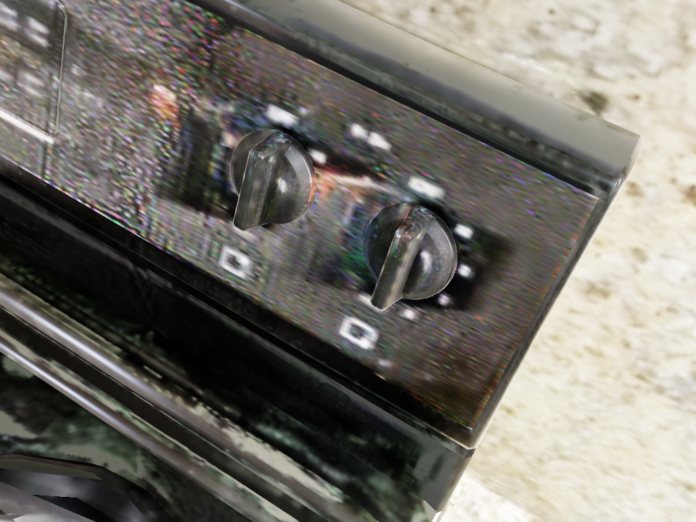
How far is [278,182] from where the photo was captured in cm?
33.7

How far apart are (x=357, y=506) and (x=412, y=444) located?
0.06 meters

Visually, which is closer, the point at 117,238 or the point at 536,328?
the point at 536,328

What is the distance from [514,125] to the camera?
0.975ft

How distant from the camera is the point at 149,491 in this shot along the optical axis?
0.47 m

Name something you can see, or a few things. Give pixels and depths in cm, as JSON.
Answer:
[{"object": "burner knob", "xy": [425, 264], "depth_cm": 32.2}]

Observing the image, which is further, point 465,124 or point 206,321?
point 206,321

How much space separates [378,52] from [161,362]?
0.961 feet

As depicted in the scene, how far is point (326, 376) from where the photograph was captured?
1.507 feet

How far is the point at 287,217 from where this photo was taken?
346mm

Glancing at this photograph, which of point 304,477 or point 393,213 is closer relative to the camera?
point 393,213

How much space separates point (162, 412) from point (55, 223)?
5.84 inches

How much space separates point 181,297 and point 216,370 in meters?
0.06

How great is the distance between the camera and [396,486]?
48.5cm

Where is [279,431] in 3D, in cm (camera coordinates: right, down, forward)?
(-4.5, 11.3, 49.8)

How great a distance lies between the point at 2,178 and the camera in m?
0.51

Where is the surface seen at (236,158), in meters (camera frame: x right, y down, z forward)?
(-0.051, -0.047, 0.343)

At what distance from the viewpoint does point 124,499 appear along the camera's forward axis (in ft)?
1.52
